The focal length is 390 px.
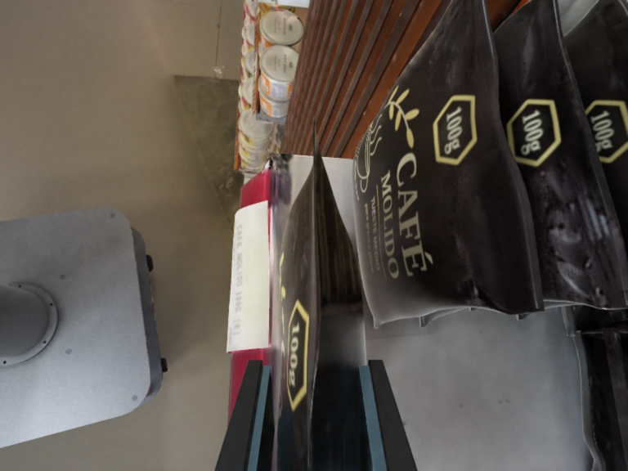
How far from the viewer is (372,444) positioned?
91 millimetres

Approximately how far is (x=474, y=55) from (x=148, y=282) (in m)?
1.204

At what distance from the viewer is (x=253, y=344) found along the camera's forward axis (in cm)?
19.4

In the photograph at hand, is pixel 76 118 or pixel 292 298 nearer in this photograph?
pixel 292 298

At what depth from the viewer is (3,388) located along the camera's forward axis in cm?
90.2

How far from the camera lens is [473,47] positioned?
0.419 feet

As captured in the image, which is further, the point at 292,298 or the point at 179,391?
the point at 179,391

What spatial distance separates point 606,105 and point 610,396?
15.3 centimetres

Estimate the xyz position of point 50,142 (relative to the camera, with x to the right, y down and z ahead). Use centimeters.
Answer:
(-101.3, -35.7, 150.1)

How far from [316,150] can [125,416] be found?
1480 mm

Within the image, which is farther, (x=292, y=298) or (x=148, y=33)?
(x=148, y=33)

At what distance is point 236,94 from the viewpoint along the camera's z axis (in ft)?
5.609

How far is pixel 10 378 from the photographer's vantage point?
2.986ft

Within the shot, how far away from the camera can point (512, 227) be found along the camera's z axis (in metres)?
0.111

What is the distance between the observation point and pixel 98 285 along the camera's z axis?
1001mm

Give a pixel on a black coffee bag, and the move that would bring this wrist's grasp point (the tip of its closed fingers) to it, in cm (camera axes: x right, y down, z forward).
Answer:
[334, 358], offset (0.5, -2.0, -2.3)

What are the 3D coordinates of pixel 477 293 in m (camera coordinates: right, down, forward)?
(0.049, 0.018, 0.118)

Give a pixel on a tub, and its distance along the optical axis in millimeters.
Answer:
(269, 107), 1086 millimeters

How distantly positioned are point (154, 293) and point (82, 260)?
430 mm
